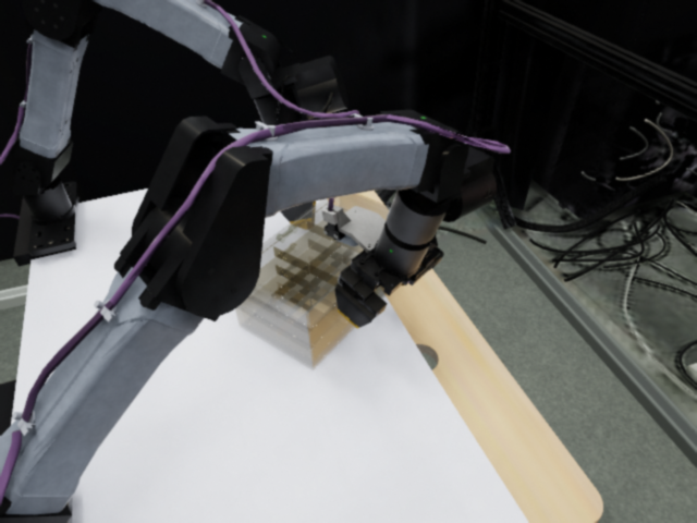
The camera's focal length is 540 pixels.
Taking 30 in as the threshold, is the surface at (389, 149) beyond it from the camera? Return JSON.
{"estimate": false}
How far into the scene is the surface at (64, 149), counting from the camera? (in inches) No need to be exact. Return JSON.
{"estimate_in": 33}
Please report the distance between the lens and the surface at (357, 209). (in inches) No need to be exact. Return JSON.
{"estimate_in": 27}
